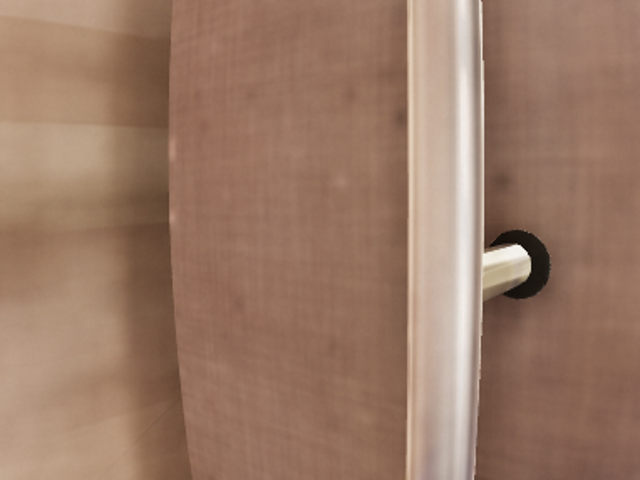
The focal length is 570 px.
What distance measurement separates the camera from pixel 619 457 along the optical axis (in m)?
0.09

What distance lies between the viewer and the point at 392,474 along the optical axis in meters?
0.12

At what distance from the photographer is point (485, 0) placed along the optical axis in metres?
0.09

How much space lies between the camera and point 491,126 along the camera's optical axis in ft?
0.32

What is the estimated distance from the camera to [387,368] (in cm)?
11.5

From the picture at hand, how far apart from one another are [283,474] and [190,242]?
66 millimetres

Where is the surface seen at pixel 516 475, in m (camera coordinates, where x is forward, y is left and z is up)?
(0.098, -0.037, -0.045)

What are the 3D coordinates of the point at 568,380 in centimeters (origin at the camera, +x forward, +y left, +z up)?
(9.0, -4.3, -2.5)

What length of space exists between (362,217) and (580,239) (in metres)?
0.04

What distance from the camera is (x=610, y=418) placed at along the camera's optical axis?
8.5 cm

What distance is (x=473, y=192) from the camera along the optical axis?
6.9 cm

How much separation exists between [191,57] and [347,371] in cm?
9.2

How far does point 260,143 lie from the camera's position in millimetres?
133

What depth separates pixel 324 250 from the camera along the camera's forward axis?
0.12 meters

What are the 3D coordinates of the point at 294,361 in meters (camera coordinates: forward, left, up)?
(0.132, 0.006, -0.028)
